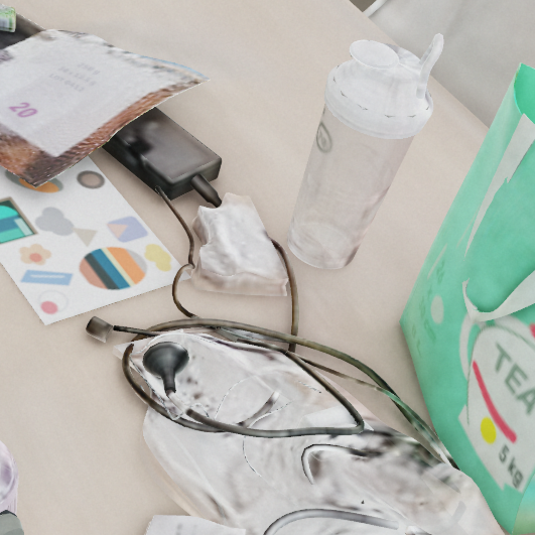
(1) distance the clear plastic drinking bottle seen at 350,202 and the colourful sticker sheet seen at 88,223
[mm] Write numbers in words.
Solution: two hundred forty-nine millimetres
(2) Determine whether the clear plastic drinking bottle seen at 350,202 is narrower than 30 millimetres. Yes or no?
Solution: no
